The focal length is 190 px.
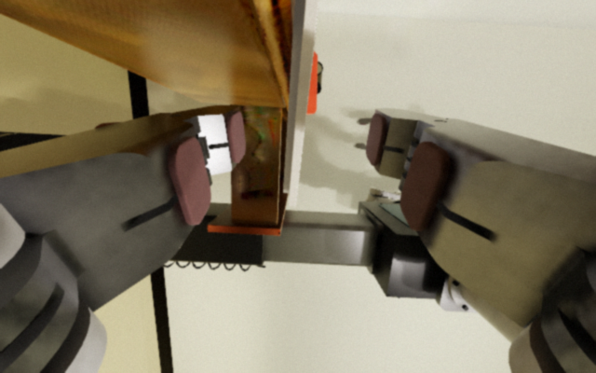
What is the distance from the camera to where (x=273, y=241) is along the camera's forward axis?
53.6 centimetres

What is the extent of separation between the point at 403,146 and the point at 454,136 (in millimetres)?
44

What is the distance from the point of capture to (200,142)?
0.306 feet

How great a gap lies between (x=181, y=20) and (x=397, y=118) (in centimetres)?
13.3

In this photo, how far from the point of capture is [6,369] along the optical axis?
0.084ft

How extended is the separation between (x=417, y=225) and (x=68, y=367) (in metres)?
0.088

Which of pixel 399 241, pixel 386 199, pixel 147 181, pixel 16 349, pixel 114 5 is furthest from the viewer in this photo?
pixel 386 199

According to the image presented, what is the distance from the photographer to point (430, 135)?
6.8 centimetres

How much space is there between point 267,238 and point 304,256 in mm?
115

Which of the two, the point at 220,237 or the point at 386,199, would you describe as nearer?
the point at 220,237

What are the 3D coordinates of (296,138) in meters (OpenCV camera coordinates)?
(-0.001, -0.031, 0.124)

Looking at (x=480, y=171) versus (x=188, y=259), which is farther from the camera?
(x=188, y=259)

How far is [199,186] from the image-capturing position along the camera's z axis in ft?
0.238

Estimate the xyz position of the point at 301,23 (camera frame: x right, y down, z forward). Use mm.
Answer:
(2, -90, 108)

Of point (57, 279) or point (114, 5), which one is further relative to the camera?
point (114, 5)

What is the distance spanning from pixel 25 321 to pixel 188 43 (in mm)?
167

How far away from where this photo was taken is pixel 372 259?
53.9 centimetres

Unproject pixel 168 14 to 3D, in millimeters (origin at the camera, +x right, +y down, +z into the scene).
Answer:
(-71, -94, 107)

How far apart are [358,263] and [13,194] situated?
60.2cm

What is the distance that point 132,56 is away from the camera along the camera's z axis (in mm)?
166

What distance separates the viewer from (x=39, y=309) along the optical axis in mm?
29

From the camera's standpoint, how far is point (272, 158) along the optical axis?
1.304ft

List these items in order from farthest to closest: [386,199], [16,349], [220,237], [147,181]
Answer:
1. [386,199]
2. [220,237]
3. [147,181]
4. [16,349]
